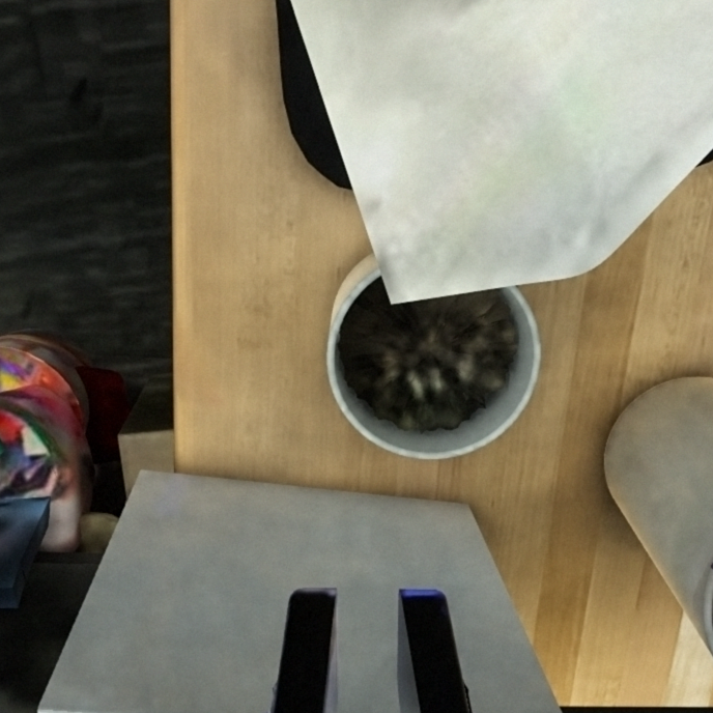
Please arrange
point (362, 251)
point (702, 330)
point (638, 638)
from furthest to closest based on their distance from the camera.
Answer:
1. point (638, 638)
2. point (702, 330)
3. point (362, 251)

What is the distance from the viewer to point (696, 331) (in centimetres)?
35.9

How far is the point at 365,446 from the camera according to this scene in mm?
364

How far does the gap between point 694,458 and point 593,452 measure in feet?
0.274

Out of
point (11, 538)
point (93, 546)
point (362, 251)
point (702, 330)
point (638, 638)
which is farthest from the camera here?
point (93, 546)

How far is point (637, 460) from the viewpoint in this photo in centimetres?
32.8

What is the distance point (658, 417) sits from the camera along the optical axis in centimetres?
33.3

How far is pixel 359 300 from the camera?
0.303 m

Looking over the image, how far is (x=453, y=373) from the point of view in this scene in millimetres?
313

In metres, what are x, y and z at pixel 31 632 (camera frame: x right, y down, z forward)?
(-0.452, 0.384, 1.068)

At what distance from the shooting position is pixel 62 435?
1.117m

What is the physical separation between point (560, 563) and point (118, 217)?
1.108 m

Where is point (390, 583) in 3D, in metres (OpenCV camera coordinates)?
(0.013, 0.089, 0.299)

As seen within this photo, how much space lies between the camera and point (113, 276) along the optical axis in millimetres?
1343

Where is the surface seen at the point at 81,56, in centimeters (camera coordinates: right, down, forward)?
(-44.3, -48.3, 122.7)

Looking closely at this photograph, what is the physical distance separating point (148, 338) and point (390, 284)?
126.5 cm

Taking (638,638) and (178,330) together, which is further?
(638,638)

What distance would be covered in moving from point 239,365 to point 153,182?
103.9 centimetres

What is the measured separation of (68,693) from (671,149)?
21.4 cm

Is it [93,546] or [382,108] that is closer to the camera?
[382,108]

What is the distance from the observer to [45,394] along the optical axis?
3.746ft

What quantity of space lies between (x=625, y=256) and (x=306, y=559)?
193 mm

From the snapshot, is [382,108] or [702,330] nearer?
[382,108]
